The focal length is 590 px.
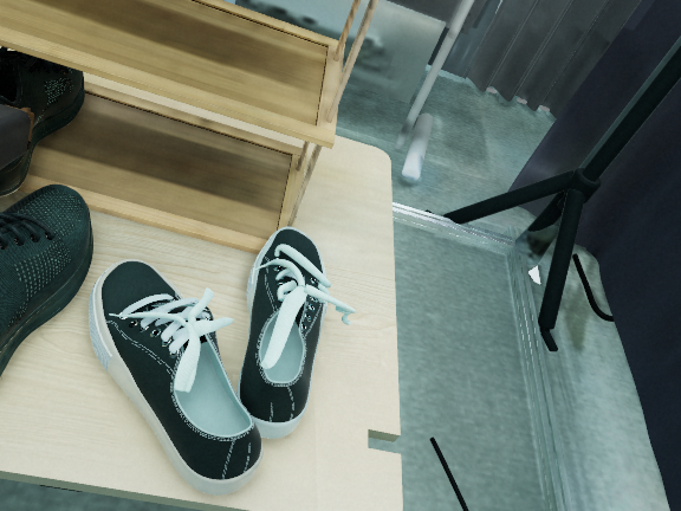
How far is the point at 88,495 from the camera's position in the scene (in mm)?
1211

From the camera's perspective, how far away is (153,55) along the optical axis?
59.9 centimetres

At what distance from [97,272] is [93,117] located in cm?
25.5

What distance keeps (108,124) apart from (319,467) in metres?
0.510

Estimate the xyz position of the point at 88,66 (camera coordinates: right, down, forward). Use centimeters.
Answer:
(-23.2, -17.4, 54.7)

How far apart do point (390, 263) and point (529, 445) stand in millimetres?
1104

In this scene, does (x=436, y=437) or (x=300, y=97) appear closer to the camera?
(x=300, y=97)

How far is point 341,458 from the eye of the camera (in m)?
0.571

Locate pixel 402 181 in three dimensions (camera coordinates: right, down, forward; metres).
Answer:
(0.240, -0.285, 2.283)

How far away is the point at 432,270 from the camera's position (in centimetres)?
199.5

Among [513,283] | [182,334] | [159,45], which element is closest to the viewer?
[182,334]

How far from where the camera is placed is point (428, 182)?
2.334m

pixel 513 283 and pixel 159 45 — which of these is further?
pixel 513 283

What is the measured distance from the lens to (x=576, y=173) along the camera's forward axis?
1.819 metres

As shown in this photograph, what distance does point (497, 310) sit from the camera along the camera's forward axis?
196.5 centimetres

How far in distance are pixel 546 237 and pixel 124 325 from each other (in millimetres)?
1768

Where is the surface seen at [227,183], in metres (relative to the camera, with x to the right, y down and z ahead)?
(-0.146, -0.093, 0.768)

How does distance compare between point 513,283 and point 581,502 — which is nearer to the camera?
point 581,502

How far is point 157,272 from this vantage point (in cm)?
59.8

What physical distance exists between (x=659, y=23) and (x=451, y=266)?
0.997 m

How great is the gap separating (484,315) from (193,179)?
1377 mm

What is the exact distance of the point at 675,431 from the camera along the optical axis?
169.5 cm

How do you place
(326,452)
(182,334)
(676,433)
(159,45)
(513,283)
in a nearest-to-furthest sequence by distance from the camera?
(182,334) → (326,452) → (159,45) → (676,433) → (513,283)
